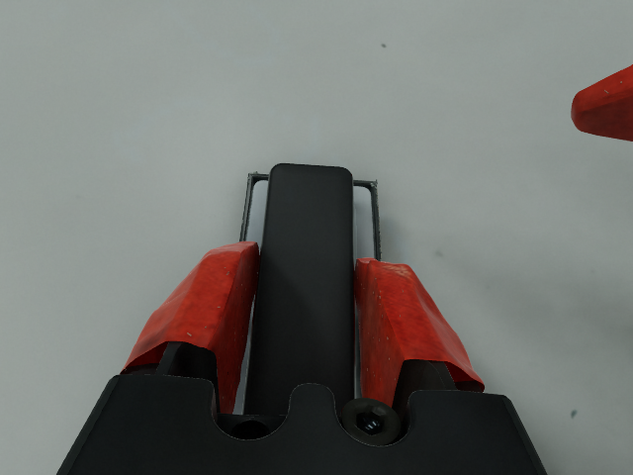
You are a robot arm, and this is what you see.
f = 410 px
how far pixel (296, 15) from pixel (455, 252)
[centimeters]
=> approx 15.9 cm
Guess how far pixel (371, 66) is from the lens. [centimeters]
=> Somewhere near 21.2 cm.
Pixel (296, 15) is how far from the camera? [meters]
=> 0.227 m from the camera.
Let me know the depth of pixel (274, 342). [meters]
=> Somewhere near 0.100 m.
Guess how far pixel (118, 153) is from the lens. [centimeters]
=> The depth is 17.2 cm.
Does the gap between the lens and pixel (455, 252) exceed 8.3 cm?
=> Yes.
